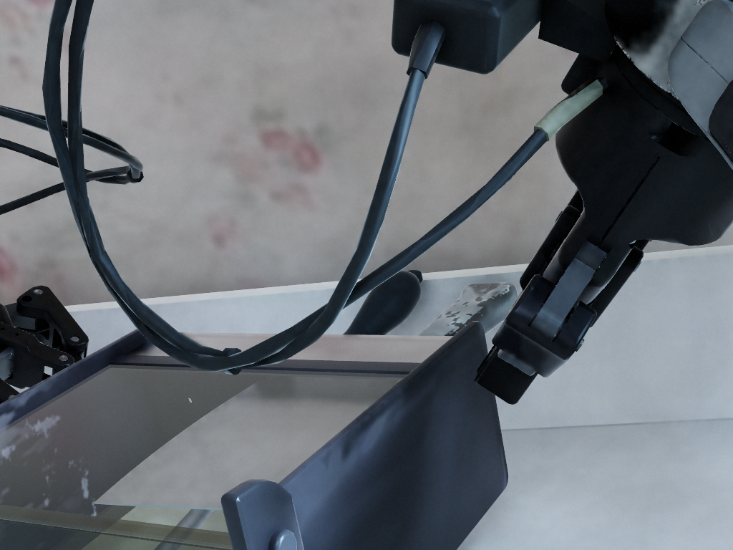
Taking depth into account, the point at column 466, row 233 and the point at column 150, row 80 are 22.7 centimetres apart.
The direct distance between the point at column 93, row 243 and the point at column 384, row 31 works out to 33.6 centimetres.
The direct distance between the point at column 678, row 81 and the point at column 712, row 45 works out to 1.7 centimetres.
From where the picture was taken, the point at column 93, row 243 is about 43.0 centimetres away.
